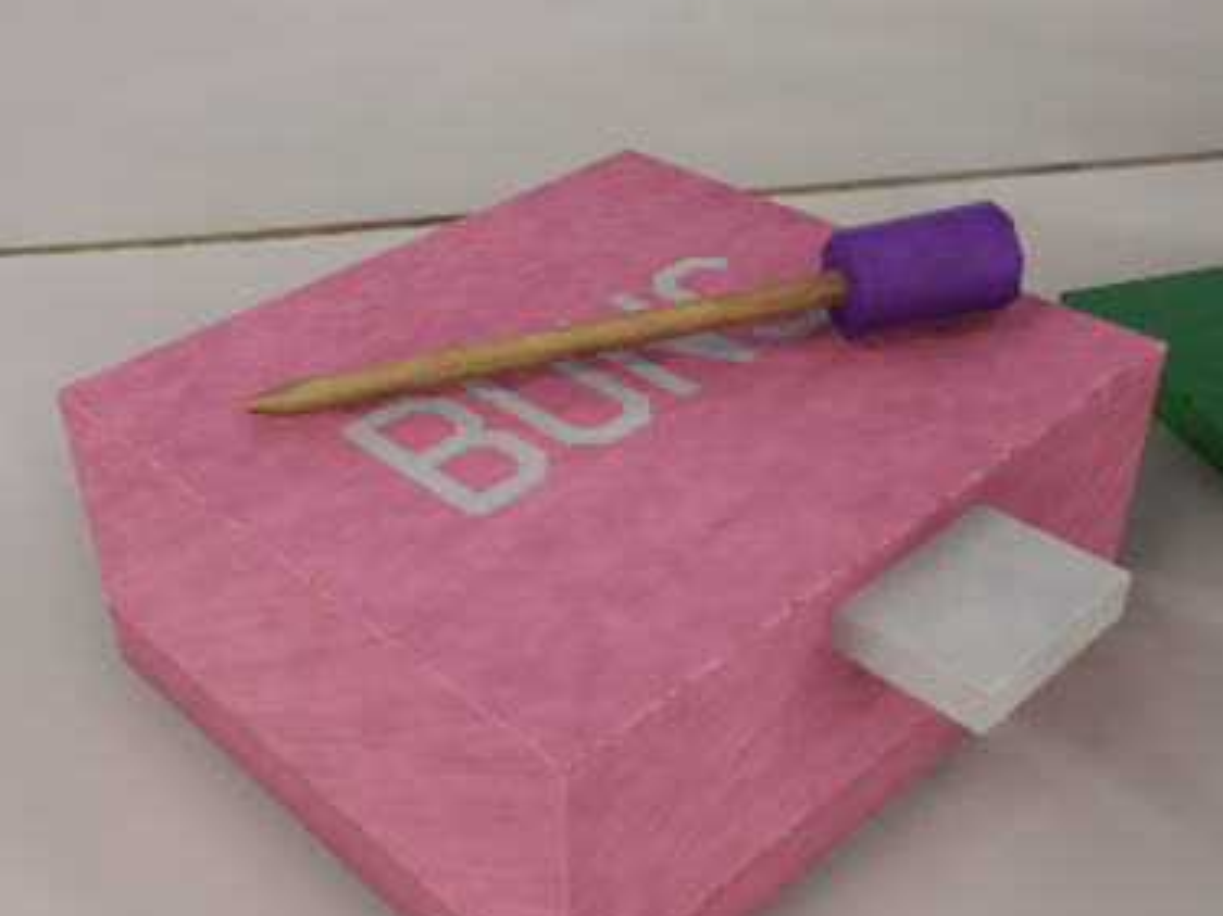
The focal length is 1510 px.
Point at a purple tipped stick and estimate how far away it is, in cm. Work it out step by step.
Pixel: (898, 268)
Edge pixels: (247, 404), (1020, 250)
Size in pixels = √((1020 − 247)² + (404 − 250)²) = 788 px
Actual size ≈ 9.5 cm
Distance = focal length × actual size / size in pixels = 1510 × 9.5 / 788 = 18.2 cm
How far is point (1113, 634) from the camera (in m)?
0.21
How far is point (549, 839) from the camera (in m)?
0.14
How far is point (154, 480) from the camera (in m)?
0.18
